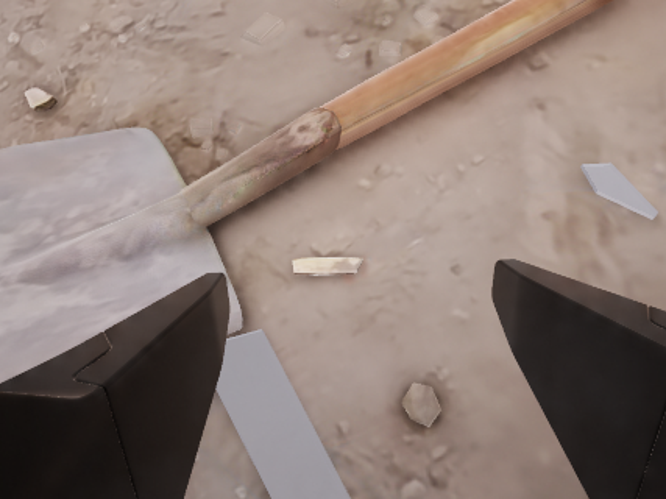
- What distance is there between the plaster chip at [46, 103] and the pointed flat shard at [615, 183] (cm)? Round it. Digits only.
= 51
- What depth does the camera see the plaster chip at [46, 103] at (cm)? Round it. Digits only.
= 46
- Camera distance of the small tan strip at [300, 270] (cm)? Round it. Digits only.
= 37
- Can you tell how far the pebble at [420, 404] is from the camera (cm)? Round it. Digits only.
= 32
